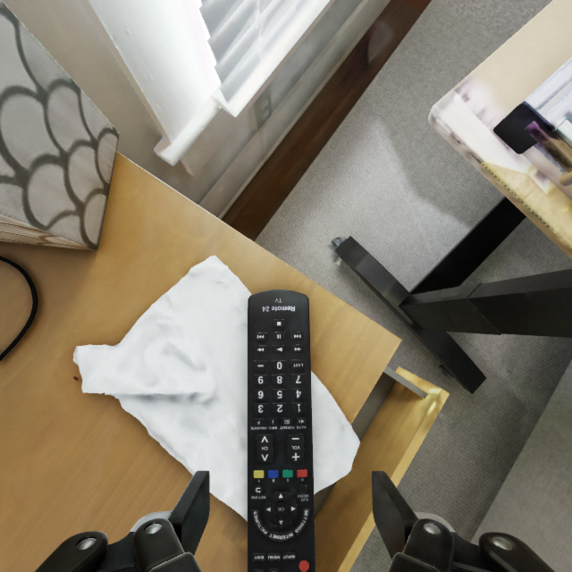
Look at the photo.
the black power cord seen at (16, 341) distance from viewpoint = 23.6 cm
the black remote seen at (289, 442) camera distance = 21.2 cm
farther-by the spot at pixel (486, 289) vs the spot at pixel (77, 243) = 32.3 cm
nearest pick (the spot at pixel (171, 174), the spot at pixel (496, 373)) = the spot at pixel (171, 174)
camera range to the spot at pixel (356, 46) = 111.6 cm
